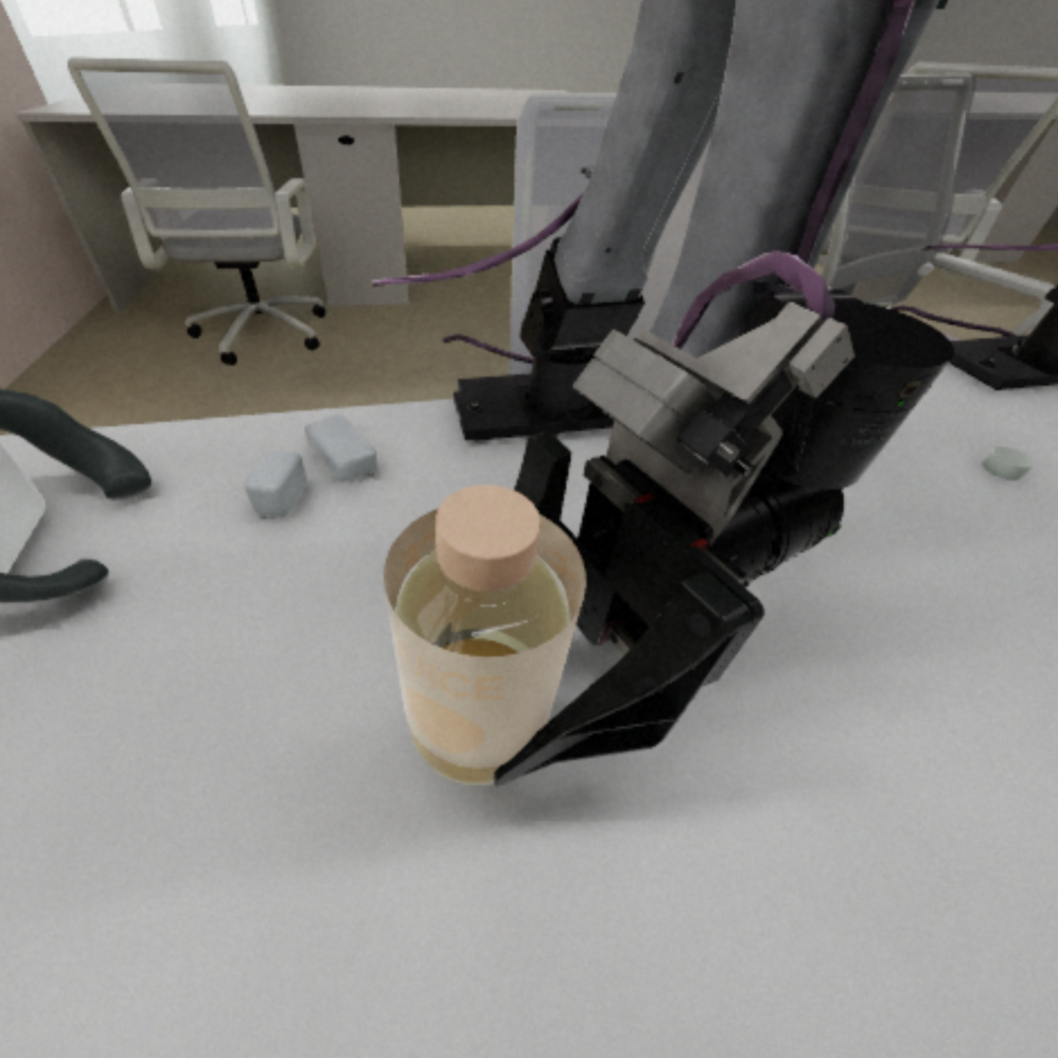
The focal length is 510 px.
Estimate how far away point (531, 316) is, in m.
0.443
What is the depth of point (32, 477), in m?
0.444
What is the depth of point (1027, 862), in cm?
25.5
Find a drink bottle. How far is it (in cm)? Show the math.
Pixel: (468, 675)
Edge pixels: (395, 645), (568, 652)
Apparent span = sqrt((568 - 395)^2 + (652 - 645)^2) = 173 px
Actual span ≈ 5.7 cm
Depth = focal length * actual span / apparent span = 510 * 5.7 / 173 = 16.8 cm
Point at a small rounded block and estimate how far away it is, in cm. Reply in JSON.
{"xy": [330, 443], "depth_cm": 44.8}
